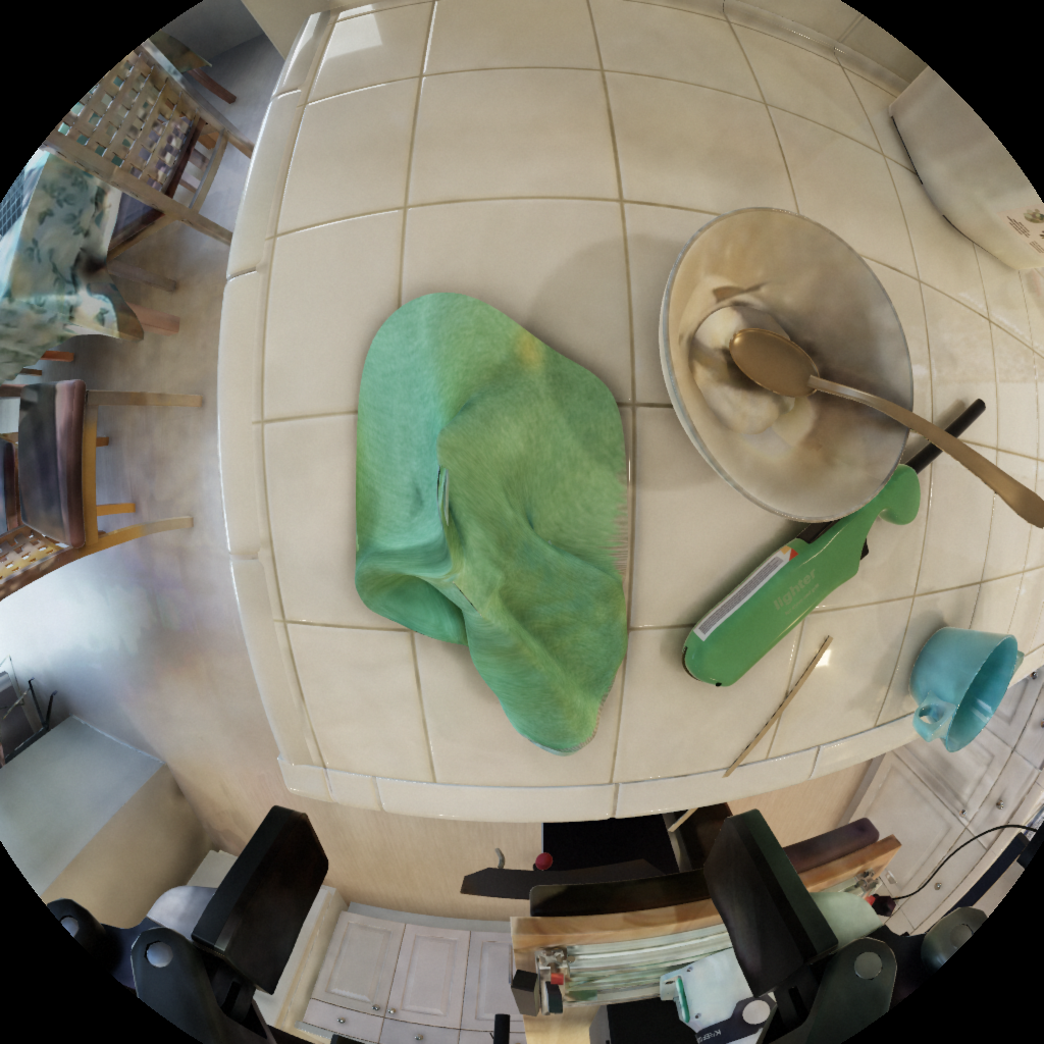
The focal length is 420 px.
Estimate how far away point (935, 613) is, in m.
0.206
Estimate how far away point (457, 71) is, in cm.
14.8
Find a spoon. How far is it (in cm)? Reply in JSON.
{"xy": [748, 349], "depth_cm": 16.6}
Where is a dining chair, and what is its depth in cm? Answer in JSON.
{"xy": [149, 222], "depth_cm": 57.0}
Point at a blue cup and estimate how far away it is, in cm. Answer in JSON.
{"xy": [962, 669], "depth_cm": 15.9}
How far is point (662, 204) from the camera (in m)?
0.166
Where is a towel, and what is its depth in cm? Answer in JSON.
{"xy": [487, 453], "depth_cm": 16.8}
